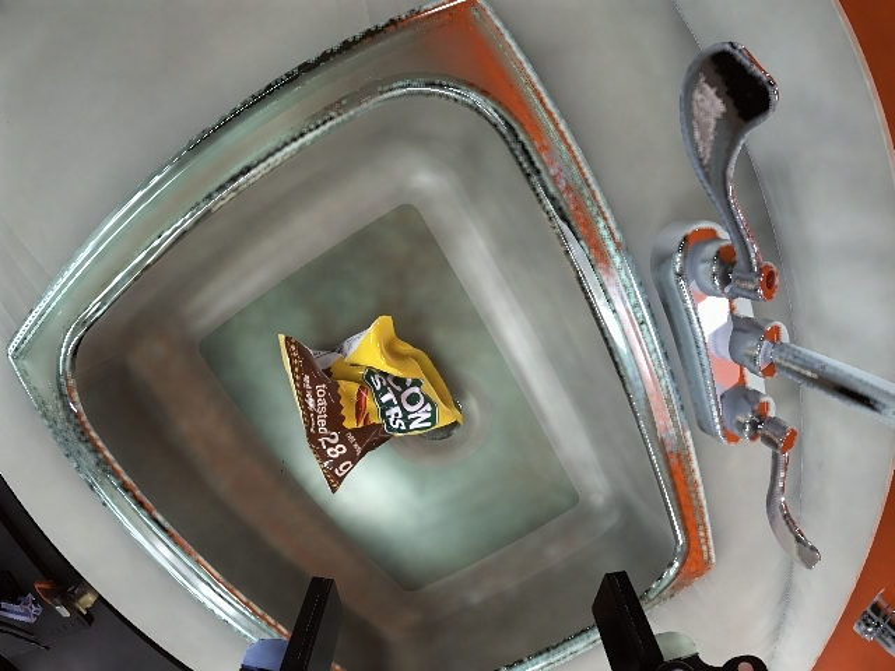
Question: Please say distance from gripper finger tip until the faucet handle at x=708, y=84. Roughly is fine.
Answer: Distance is 7 inches.

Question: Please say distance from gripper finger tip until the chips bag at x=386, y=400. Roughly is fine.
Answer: Distance is 6 inches.

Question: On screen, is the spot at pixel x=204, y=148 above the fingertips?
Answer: Yes.

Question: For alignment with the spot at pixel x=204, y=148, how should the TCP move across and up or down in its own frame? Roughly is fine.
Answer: Move 5 inches left and 6 inches up.

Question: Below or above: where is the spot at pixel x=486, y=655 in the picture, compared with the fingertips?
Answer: The spot at pixel x=486, y=655 appears below the fingertips in the picture.

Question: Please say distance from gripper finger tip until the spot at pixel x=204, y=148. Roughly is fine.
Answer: Distance is 8 inches.

